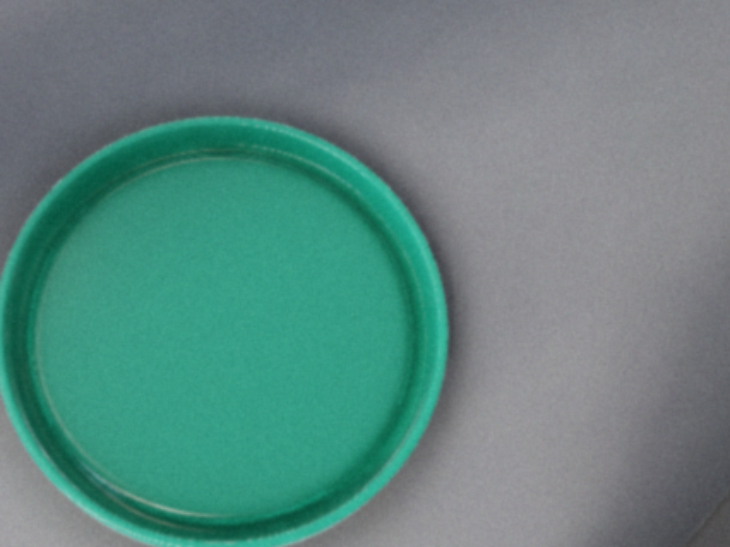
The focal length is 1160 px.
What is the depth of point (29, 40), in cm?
26.9
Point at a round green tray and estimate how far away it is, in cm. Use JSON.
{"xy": [254, 379], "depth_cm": 23.4}
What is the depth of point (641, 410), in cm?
23.7
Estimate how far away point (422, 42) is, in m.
0.272
